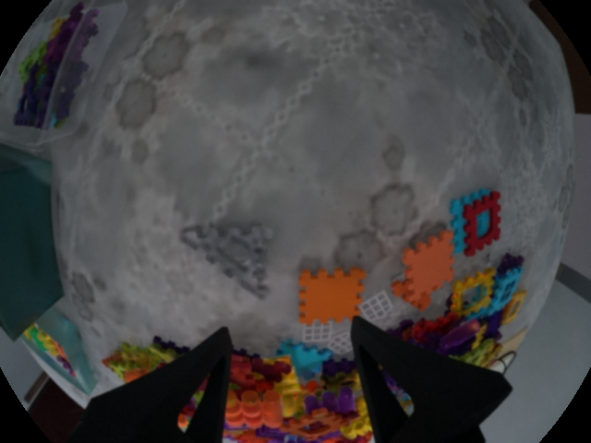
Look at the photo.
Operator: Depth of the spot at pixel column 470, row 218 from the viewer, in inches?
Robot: approximately 5.4 inches
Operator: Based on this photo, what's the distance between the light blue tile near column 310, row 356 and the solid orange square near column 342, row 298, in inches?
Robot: approximately 2.7 inches
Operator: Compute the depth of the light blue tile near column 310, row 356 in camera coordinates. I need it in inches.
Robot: approximately 6.9 inches
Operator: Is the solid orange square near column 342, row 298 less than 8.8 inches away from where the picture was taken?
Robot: yes
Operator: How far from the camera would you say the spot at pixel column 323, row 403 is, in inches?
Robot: approximately 5.8 inches
